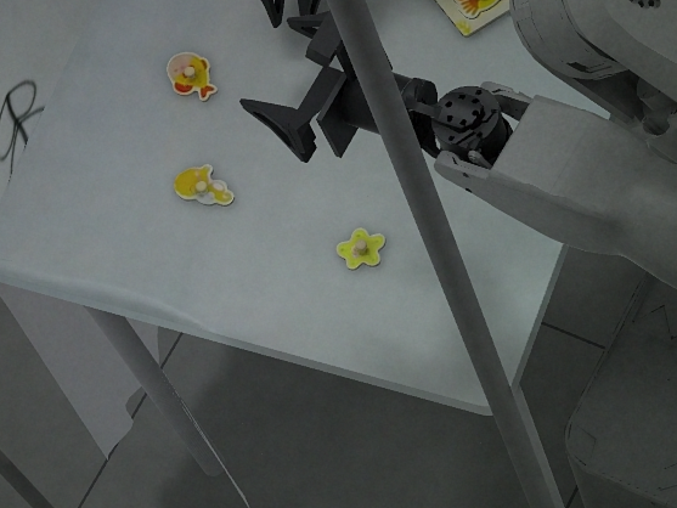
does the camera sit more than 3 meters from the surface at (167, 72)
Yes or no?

No.

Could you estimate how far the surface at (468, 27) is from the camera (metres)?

2.44 meters.

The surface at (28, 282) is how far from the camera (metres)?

2.43 meters.

